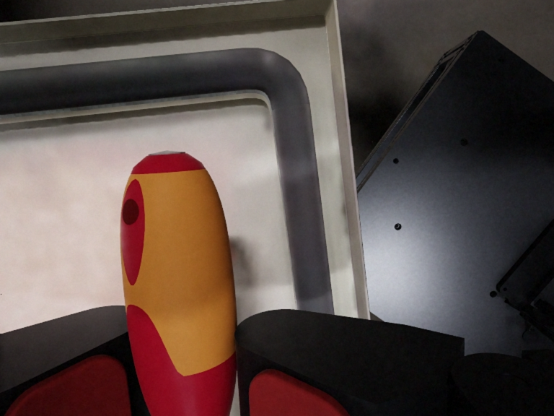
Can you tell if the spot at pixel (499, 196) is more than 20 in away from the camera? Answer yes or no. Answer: Yes.
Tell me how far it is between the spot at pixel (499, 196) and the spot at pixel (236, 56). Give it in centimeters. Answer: 68.4 cm.
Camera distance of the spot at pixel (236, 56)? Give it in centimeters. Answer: 15.3 cm.
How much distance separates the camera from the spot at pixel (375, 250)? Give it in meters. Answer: 0.729 m.
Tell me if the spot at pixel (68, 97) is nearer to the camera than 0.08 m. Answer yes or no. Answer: No.
